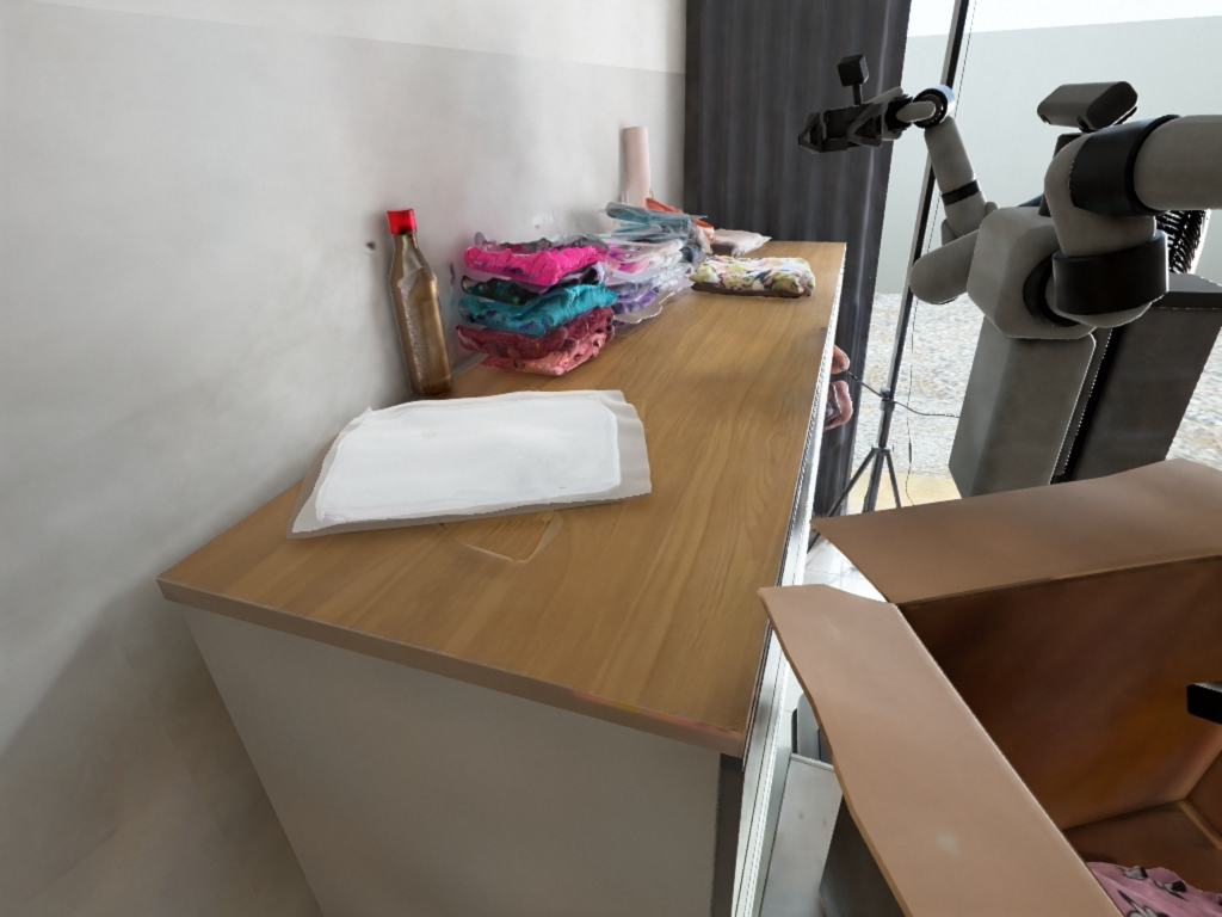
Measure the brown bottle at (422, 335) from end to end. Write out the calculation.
Physical size ≈ 19.8 cm
Edges: (403, 235), (435, 396)
Apparent size = √((435 - 403)² + (396 - 235)²) = 164 px
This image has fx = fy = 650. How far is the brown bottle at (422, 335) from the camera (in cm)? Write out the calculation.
Depth = focal length × physical size / apparent size = 650 × 19.8 / 164 = 78.5 cm
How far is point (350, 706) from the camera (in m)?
0.521
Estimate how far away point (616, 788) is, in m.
0.449
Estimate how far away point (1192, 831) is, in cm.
61.1
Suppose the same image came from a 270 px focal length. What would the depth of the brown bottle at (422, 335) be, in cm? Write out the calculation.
Depth = focal length × physical size / apparent size = 270 × 19.8 / 164 = 32.6 cm
